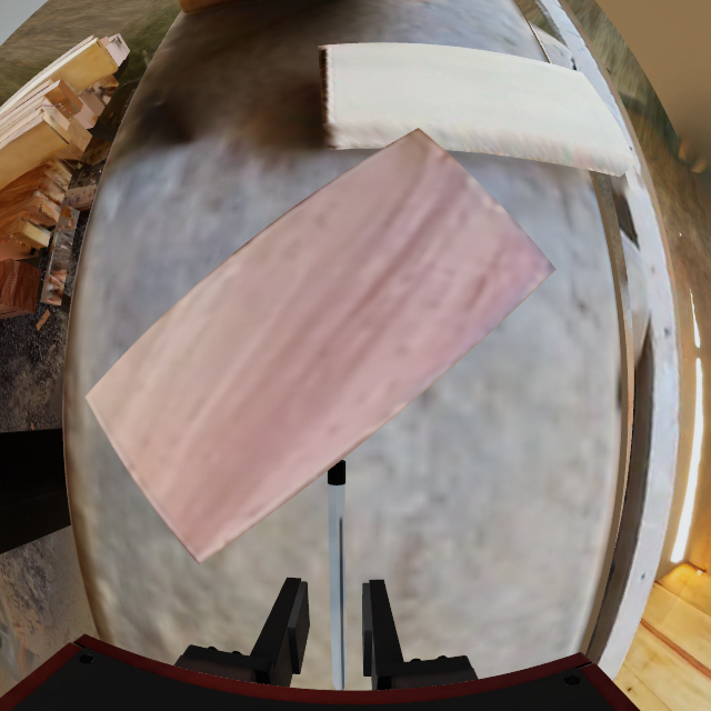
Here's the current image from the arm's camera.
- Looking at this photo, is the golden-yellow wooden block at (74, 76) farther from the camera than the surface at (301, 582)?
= Yes.
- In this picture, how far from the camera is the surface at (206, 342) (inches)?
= 4.5
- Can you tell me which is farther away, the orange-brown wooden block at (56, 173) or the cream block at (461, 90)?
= orange-brown wooden block
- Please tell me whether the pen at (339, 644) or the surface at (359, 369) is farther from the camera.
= pen at (339, 644)
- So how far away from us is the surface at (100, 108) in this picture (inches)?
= 17.4
